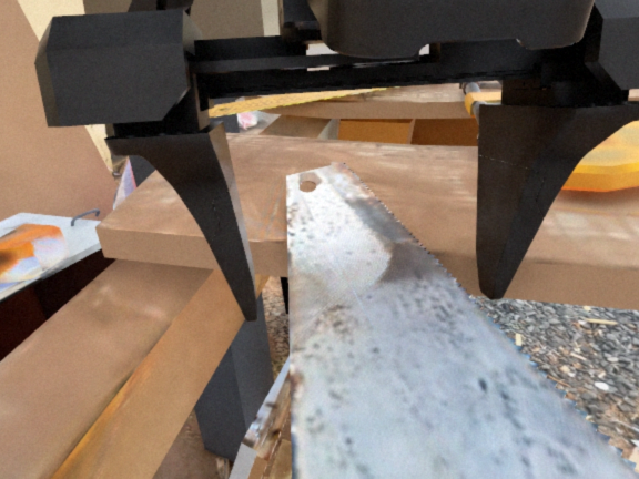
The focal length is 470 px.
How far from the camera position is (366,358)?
147 mm

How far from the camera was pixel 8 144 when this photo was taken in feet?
5.295

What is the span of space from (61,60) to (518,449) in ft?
0.480

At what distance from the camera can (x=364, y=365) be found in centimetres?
14.4

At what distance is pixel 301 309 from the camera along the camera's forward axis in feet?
0.563

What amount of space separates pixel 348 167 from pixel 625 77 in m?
0.184

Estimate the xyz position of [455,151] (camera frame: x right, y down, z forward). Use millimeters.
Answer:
(95, -62, 339)

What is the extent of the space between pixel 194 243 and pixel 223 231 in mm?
100

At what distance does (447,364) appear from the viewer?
14.3 cm

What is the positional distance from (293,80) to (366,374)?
93 mm

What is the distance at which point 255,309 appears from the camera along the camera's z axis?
6.51 inches

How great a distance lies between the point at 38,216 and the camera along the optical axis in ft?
3.742

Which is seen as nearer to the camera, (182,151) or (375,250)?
(182,151)

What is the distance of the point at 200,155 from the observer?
5.09 inches

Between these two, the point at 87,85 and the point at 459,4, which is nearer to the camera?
the point at 459,4

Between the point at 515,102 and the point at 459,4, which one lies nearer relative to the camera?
the point at 459,4

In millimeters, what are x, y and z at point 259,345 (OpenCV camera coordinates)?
(-136, 236, 1043)
